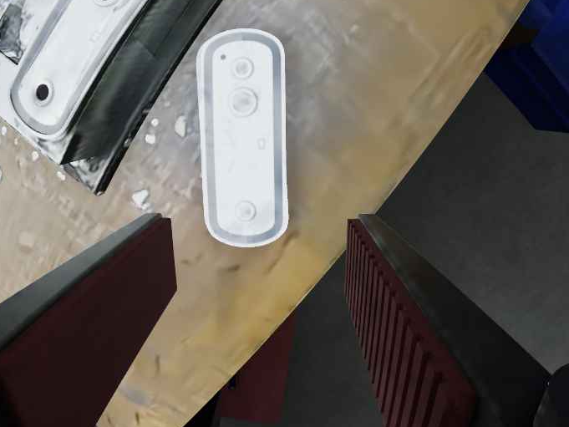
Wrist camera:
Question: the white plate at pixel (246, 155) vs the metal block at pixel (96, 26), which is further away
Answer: The white plate is further away.

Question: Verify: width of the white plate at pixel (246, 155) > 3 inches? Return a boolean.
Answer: False

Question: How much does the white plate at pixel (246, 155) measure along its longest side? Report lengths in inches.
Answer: Around 3.9 inches long.

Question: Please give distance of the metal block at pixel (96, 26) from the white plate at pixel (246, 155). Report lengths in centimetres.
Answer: It's about 8.5 centimetres.

